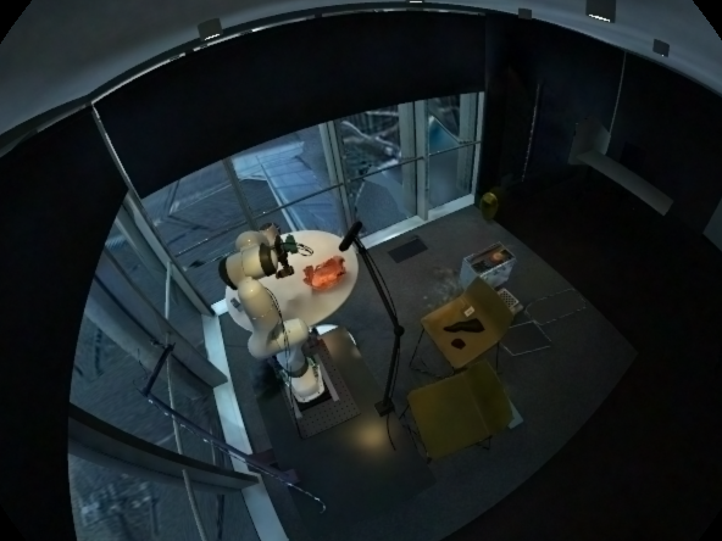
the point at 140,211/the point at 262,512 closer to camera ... The point at 262,512.
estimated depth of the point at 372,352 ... 2.58 m.
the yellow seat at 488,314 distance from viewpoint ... 1.82 m.
